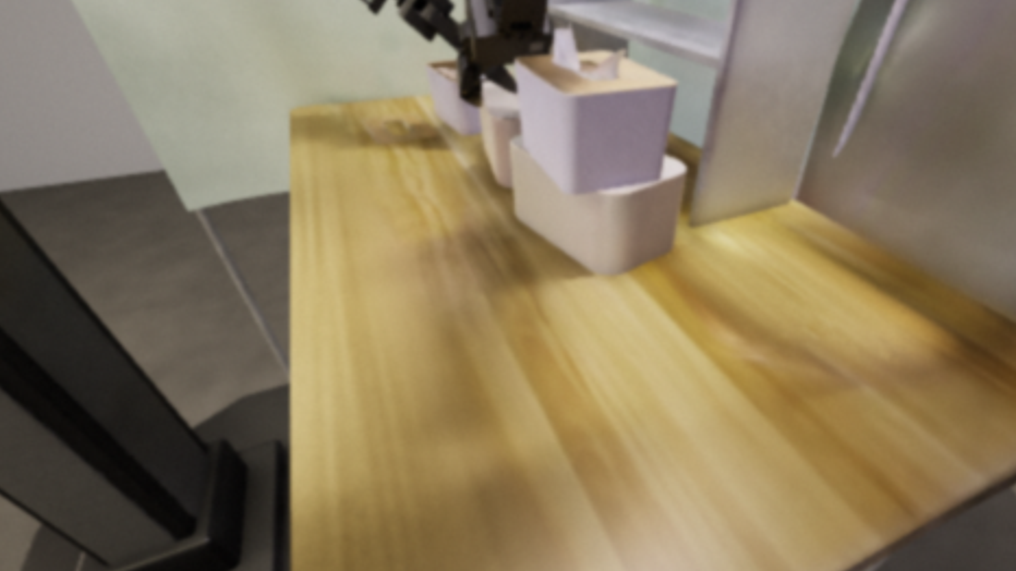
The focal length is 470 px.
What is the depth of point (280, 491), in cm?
73.9
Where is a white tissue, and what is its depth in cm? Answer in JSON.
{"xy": [561, 40], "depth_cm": 40.7}
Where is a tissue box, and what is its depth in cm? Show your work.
Pixel: (609, 147)
Endpoints: (579, 193), (593, 91)
Apparent size = √((593 − 579)² + (193 − 91)²) = 103 px
True size ≈ 8.0 cm
Depth = focal length × true size ÷ apparent size = 470 × 8.0 ÷ 103 = 36.5 cm
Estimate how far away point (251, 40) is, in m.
0.793
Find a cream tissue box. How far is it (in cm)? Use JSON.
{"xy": [633, 216], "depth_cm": 42.5}
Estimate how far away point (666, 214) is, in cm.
45.4
